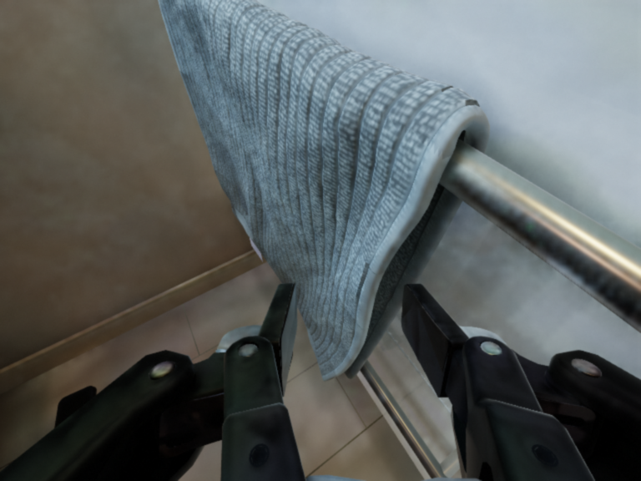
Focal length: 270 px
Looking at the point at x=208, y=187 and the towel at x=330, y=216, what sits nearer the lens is the towel at x=330, y=216.
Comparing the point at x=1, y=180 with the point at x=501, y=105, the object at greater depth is the point at x=1, y=180.
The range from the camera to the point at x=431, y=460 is 21.9 cm.
